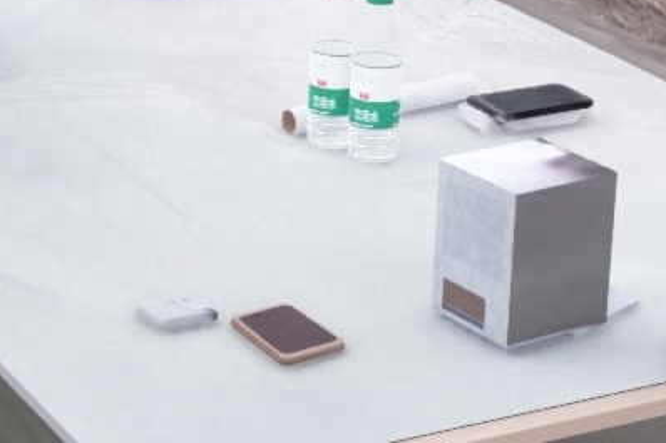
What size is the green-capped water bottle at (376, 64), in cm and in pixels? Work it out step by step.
Actual size ≈ 19.8 cm
Opposite edges: (372, 161), (379, 5)
Size in the image = √((379 - 372)² + (161 - 5)²) = 156 px
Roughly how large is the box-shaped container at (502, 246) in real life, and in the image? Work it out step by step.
Actual size ≈ 22.7 cm
Opposite edges: (518, 345), (529, 140)
Size in the image = √((529 - 518)² + (345 - 140)²) = 205 px
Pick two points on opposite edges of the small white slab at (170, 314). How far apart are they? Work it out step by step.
Actual size ≈ 7.9 cm
Opposite edges: (140, 317), (215, 310)
Size in the image = √((215 - 140)² + (317 - 310)²) = 75 px
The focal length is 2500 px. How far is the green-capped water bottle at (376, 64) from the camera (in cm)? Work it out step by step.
Distance = focal length × actual size / size in the image = 2500 × 19.8 / 156 = 317.3 cm
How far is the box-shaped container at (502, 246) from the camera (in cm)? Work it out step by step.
Distance = focal length × actual size / size in the image = 2500 × 22.7 / 205 = 276.8 cm
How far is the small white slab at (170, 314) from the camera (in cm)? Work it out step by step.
Distance = focal length × actual size / size in the image = 2500 × 7.9 / 75 = 263.3 cm
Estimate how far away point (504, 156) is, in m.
2.629
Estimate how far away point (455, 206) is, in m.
2.603
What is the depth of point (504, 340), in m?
2.566
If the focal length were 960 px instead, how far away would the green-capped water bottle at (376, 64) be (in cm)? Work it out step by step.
Distance = focal length × actual size / size in the image = 960 × 19.8 / 156 = 121.8 cm
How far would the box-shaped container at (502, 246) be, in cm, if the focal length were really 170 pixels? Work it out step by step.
Distance = focal length × actual size / size in the image = 170 × 22.7 / 205 = 18.8 cm
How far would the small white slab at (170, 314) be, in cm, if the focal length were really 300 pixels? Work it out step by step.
Distance = focal length × actual size / size in the image = 300 × 7.9 / 75 = 31.6 cm
